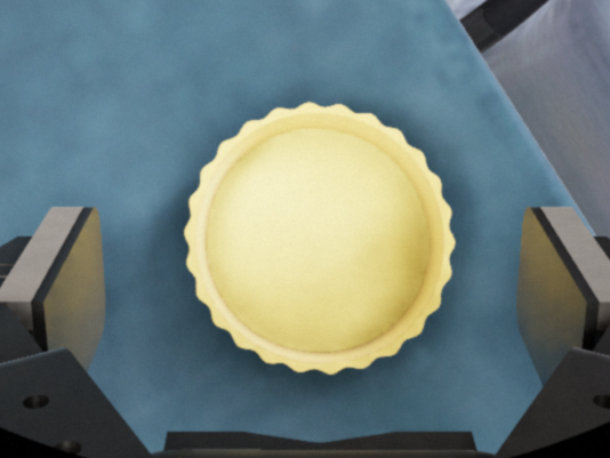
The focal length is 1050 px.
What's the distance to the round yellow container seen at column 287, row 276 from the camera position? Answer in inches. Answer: Roughly 7.7 inches.
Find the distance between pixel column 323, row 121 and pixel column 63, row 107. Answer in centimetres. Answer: It comes to 5.0 centimetres.
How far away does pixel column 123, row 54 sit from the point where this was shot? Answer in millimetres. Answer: Somewhere near 198 millimetres.
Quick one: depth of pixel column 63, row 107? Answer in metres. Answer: Approximately 0.197 metres.
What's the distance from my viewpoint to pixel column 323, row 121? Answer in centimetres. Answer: About 19.0 centimetres from the camera.
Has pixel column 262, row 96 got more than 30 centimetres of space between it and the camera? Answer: no
